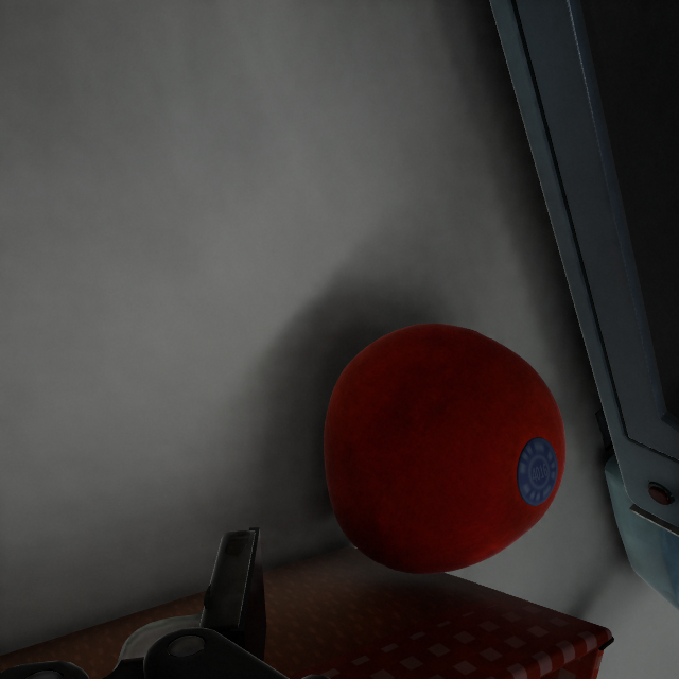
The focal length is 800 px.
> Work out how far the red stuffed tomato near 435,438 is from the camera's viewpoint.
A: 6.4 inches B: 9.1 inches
B
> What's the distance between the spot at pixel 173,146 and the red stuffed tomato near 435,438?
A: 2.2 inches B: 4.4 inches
B
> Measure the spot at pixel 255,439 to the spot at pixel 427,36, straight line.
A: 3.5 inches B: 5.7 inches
B
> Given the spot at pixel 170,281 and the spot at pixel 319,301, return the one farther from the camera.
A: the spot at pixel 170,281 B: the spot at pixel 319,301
B
